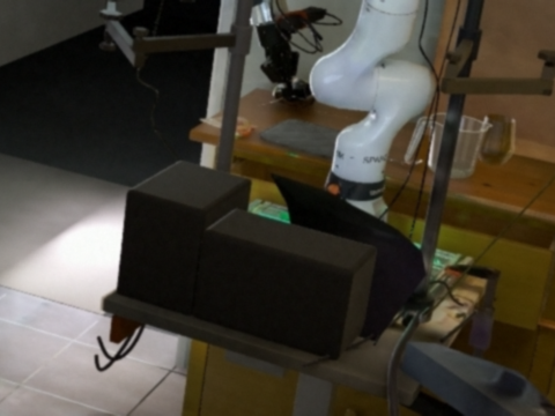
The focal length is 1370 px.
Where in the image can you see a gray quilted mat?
[313, 134]

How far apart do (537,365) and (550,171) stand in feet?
1.549

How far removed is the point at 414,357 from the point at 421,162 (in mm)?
795

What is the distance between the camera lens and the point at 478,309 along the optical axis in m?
2.792

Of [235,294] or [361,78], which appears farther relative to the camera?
[361,78]

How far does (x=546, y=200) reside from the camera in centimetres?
303.6

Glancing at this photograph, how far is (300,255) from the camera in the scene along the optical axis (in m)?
2.413

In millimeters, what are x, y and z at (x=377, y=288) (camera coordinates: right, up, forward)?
(187, -151, 2559)

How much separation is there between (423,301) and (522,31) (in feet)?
3.026

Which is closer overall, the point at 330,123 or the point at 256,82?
the point at 330,123

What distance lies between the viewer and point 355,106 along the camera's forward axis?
276.6 cm

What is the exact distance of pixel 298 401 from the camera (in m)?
3.006

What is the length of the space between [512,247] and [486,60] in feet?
1.928

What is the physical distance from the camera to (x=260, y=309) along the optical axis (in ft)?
8.086

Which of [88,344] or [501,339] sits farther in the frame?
[88,344]

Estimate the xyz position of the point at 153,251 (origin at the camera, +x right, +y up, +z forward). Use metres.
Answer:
(-0.229, -0.080, 2.515)

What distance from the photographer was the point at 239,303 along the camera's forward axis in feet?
8.128

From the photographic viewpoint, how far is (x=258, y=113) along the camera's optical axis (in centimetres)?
336.6
